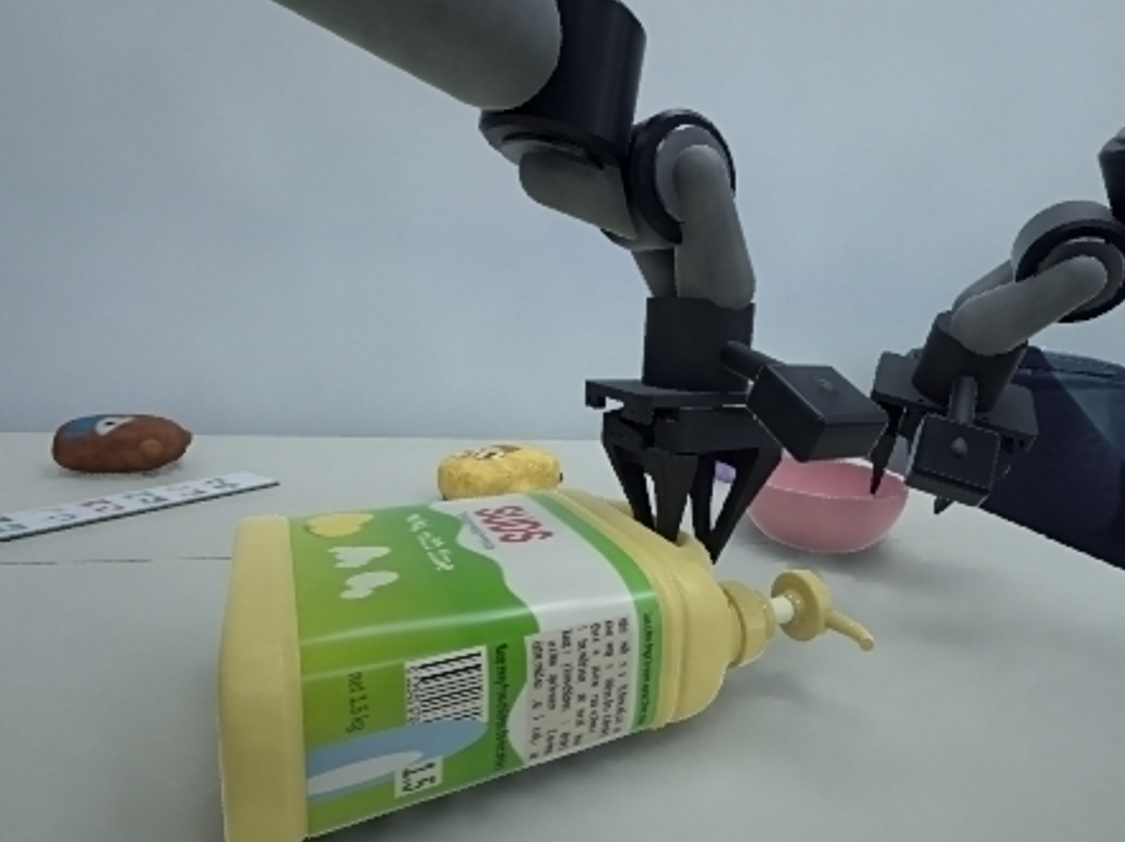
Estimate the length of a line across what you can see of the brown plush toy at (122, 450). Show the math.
Actual size ≈ 5.2 cm
Edge pixels: (122, 415), (122, 472)
Size in the image = 472 - 415 = 57 px
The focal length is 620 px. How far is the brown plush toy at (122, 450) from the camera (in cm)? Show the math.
Distance = focal length * actual size / size in the image = 620 * 5.2 / 57 = 56.6 cm
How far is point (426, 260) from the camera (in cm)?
75.0
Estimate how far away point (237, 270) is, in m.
0.708
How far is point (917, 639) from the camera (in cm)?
34.4
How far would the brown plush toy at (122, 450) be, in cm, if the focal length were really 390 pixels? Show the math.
Distance = focal length * actual size / size in the image = 390 * 5.2 / 57 = 35.6 cm
